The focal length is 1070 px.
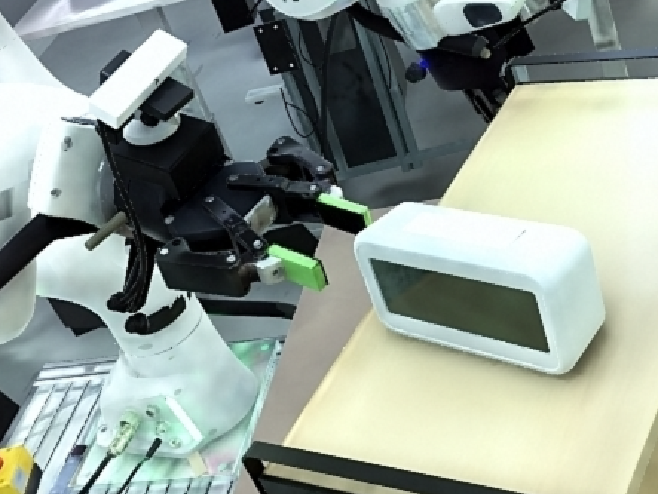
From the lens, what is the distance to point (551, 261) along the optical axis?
538mm

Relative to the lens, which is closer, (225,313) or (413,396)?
(413,396)

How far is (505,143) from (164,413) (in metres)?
0.712

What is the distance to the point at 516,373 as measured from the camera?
584 millimetres

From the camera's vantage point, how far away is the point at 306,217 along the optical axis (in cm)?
71.8

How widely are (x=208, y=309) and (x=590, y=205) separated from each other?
822 mm

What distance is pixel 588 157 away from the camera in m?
0.719

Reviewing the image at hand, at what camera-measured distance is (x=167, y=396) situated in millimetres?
1308

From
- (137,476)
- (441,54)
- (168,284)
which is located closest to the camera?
(168,284)

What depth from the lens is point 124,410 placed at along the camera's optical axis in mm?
1361

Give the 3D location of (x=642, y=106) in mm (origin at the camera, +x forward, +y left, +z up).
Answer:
(745, -218, 98)

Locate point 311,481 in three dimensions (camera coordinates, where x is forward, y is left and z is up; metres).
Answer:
(0.575, 0.010, -0.126)

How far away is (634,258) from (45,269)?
69.5cm

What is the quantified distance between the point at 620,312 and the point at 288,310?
91.2 cm

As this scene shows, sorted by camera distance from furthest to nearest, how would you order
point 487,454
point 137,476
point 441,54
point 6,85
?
point 137,476 → point 441,54 → point 6,85 → point 487,454

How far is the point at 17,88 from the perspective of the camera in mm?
817

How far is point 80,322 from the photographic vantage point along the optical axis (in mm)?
2506

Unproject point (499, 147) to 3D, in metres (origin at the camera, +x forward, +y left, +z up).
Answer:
(0.767, -0.122, 0.071)

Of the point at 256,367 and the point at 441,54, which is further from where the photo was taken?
the point at 256,367

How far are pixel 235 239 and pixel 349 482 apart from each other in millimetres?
191

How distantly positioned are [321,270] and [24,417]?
1013 mm

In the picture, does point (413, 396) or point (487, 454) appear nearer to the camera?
point (487, 454)

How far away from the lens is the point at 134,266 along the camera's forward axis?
30.78 inches
